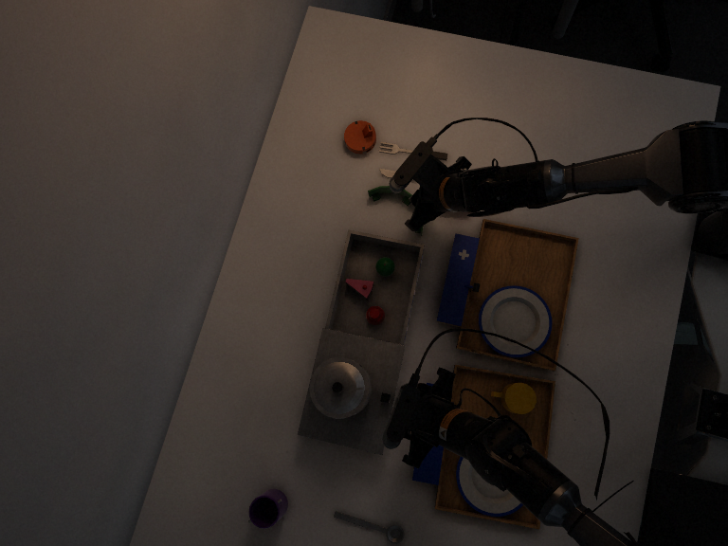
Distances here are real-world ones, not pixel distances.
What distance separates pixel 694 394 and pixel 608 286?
328mm

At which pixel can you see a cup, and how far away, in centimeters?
[520,393], 94.2 centimeters

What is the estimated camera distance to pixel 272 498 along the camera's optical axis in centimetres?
92.4

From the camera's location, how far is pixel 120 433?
85.8 cm

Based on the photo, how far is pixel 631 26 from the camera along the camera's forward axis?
1921 millimetres

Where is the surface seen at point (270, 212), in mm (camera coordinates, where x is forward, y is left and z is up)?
(1091, 175, 113)

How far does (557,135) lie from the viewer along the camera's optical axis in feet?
3.54

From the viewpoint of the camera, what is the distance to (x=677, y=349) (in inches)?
48.90

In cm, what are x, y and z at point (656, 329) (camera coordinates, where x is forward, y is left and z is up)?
(99.4, -49.9, -9.6)

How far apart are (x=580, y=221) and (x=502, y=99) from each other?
0.899 feet

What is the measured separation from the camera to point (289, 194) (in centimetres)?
109.6

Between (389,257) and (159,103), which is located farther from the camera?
(389,257)

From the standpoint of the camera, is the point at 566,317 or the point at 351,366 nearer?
the point at 351,366

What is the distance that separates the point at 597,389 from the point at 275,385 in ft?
1.81

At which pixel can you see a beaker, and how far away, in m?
(263,518), 0.963 m

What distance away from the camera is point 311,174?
110.0 centimetres

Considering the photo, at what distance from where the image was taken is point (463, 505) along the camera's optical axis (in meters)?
0.96

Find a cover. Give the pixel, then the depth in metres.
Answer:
(342, 394), 0.899 metres

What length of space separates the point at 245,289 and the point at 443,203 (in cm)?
41.3

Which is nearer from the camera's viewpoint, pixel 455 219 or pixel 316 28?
pixel 455 219

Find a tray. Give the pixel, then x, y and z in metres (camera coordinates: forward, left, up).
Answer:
(552, 275), at (1.023, -0.330, -0.004)
